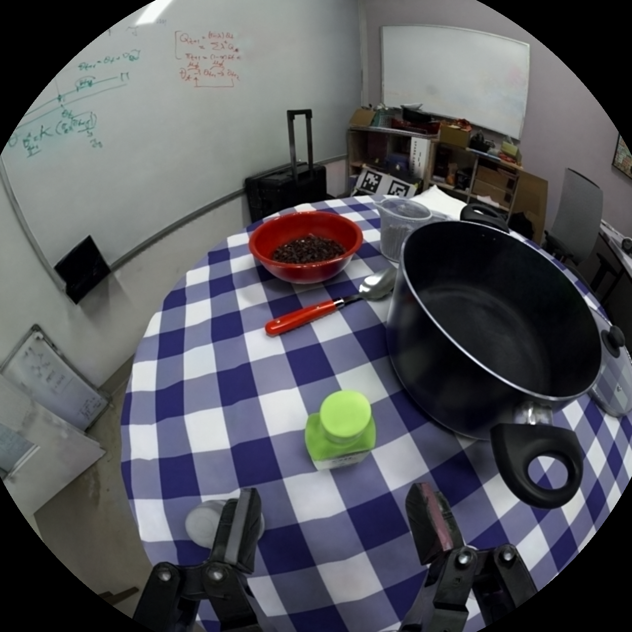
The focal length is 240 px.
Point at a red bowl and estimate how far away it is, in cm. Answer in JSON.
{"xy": [344, 233], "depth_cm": 37.2}
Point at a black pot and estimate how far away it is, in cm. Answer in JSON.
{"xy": [446, 326], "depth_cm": 27.8}
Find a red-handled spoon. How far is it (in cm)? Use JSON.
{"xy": [374, 290], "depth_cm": 32.6}
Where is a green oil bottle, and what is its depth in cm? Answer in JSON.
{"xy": [343, 433], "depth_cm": 9.6}
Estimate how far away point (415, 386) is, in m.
0.20
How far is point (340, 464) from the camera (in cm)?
16.1
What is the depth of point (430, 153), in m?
1.39
